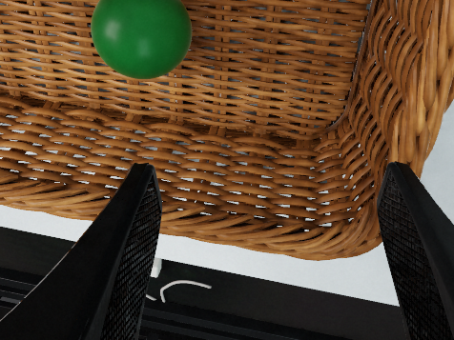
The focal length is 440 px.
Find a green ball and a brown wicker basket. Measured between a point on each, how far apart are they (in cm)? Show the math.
Green ball: pixel (148, 16), depth ≈ 17.3 cm
Brown wicker basket: pixel (408, 97), depth ≈ 15.5 cm
Difference in the image plane ≈ 10.3 cm
Depth difference = 17.3 − 15.5 = 1.8 cm
Straight-line distance = √(difference in the image plane² + depth difference²) = √(10.3² + 1.8²) = 10.5 cm
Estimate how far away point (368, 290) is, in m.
0.325
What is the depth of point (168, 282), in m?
0.364
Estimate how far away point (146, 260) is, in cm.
11.8
